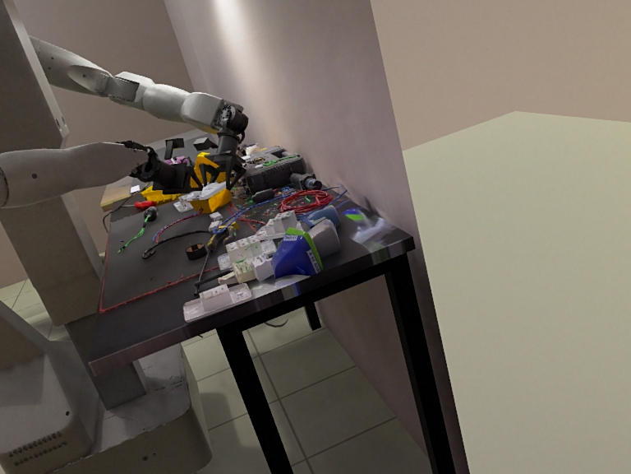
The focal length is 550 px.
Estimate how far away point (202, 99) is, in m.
1.591
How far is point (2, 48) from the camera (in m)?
1.264
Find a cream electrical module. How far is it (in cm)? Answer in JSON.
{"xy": [241, 274], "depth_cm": 98.3}
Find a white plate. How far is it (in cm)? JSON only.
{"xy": [222, 294], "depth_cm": 91.2}
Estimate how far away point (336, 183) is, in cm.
135.4
